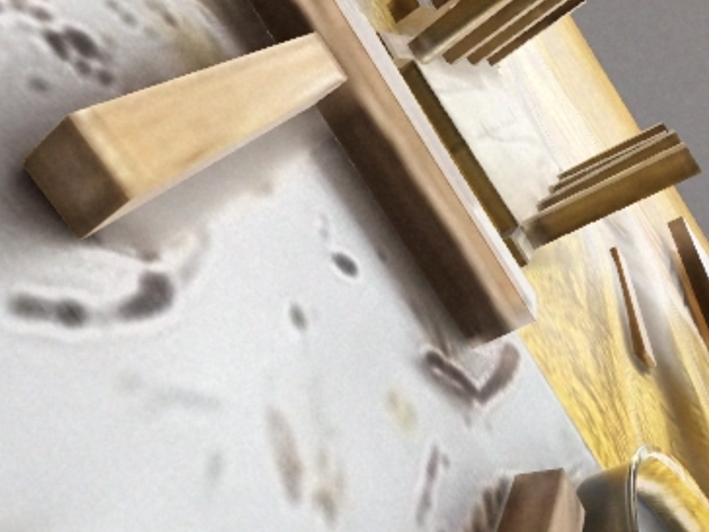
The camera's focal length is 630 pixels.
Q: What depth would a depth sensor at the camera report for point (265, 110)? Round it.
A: roughly 4 in
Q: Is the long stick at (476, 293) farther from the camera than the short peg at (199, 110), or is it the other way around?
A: the long stick
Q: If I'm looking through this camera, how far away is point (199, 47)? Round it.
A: roughly 4 in
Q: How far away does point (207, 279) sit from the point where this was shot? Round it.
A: roughly 3 in
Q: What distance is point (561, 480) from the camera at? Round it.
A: roughly 5 in
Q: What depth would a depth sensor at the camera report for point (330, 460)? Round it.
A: roughly 4 in
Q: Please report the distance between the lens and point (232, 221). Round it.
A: roughly 4 in
